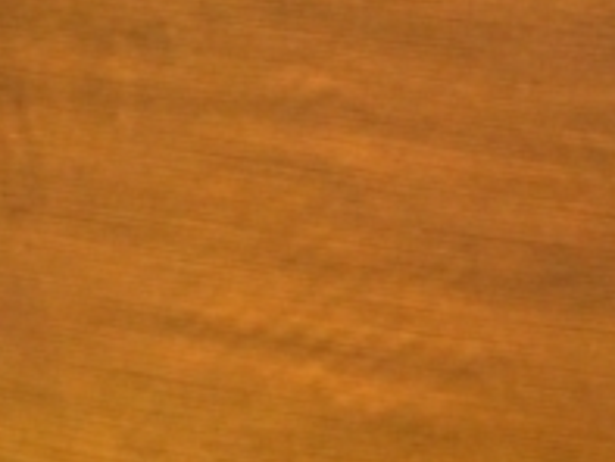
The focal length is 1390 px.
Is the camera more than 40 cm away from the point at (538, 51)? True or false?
False.

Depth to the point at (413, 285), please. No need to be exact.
About 21 cm.

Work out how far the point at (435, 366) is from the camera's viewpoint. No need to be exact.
About 21 cm.

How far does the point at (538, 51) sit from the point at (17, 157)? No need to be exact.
About 8 cm.

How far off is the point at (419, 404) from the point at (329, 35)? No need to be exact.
About 6 cm.

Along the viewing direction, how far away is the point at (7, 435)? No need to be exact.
About 22 cm.

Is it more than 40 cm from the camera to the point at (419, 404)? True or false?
False.

